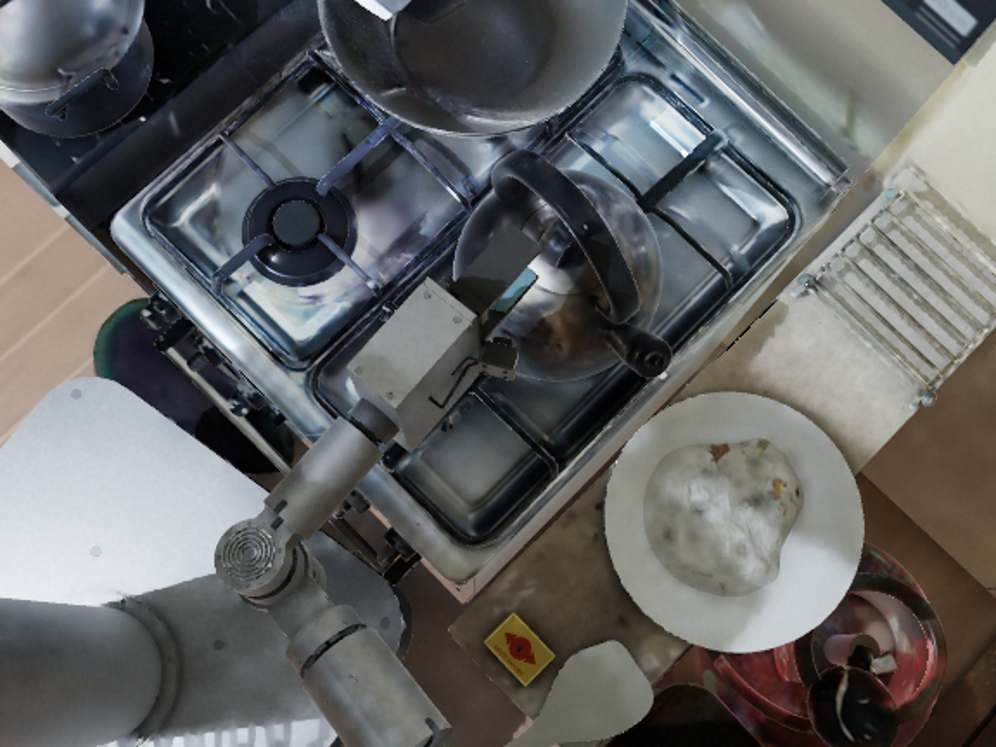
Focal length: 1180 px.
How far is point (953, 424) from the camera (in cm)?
146.9
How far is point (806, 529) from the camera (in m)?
1.029
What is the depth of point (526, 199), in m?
1.014
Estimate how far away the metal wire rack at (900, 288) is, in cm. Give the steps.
True span ~ 14.3 cm
Opposite edges: (849, 240), (966, 350)
Span in pixels = sqrt((966 - 849)**2 + (350 - 240)**2) = 161 px
Depth = focal length * true span / span in pixels = 1180 * 14.3 / 161 = 104.8 cm
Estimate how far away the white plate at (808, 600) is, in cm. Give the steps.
True span ~ 22.6 cm
Opposite edges: (603, 522), (864, 522)
Span in pixels = 864 - 603 = 261 px
Depth = focal length * true span / span in pixels = 1180 * 22.6 / 261 = 102.2 cm
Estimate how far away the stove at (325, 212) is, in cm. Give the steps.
True span ~ 23.0 cm
Opposite edges: (233, 124), (397, 282)
Span in pixels = sqrt((397 - 233)**2 + (282 - 124)**2) = 228 px
Depth = focal length * true span / span in pixels = 1180 * 23.0 / 228 = 119.0 cm
